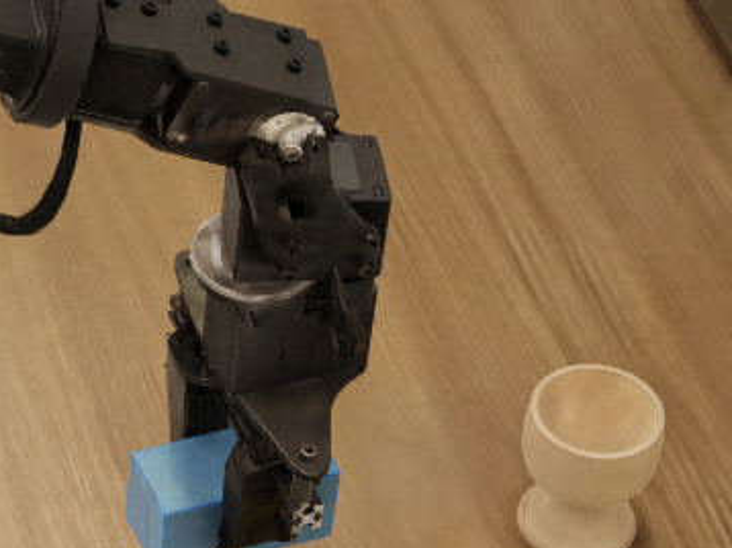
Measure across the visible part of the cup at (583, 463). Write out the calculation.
Physical size ≈ 4.6 cm
Edges: (523, 448), (650, 480)
Size in the image = √((650 - 523)² + (480 - 448)²) = 131 px
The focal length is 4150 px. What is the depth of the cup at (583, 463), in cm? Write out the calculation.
Depth = focal length · physical size / size in the image = 4150 · 4.6 / 131 = 145.7 cm
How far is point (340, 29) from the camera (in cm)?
169.6
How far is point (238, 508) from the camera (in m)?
1.296
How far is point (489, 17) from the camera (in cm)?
170.6
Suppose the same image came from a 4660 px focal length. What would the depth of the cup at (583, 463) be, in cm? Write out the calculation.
Depth = focal length · physical size / size in the image = 4660 · 4.6 / 131 = 163.6 cm
